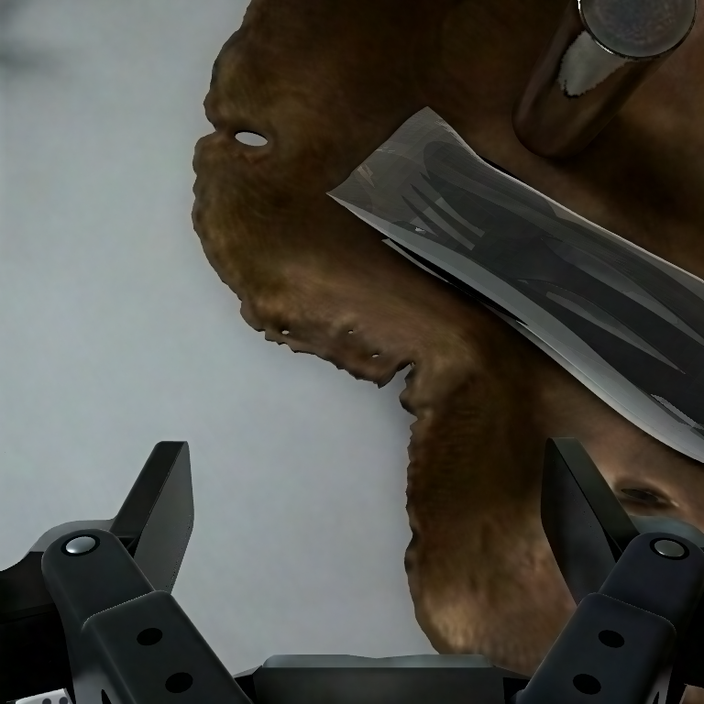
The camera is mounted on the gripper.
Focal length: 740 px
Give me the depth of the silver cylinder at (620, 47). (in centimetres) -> 20.3 centimetres
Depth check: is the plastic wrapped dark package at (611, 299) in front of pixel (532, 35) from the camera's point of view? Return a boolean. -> true
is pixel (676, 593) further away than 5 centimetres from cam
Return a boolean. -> true
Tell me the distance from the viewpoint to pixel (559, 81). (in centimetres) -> 23.2 centimetres
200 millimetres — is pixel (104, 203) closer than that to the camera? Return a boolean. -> false
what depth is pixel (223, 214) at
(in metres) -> 0.239 metres
